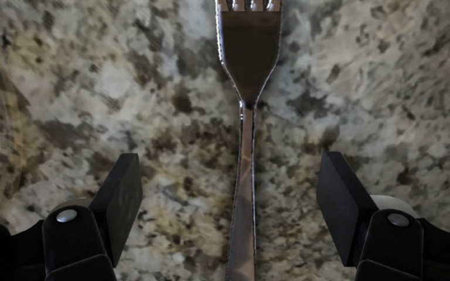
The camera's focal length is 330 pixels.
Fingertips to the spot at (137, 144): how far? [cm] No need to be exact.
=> 4
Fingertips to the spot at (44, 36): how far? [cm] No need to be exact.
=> 9
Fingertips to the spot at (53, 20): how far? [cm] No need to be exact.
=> 9
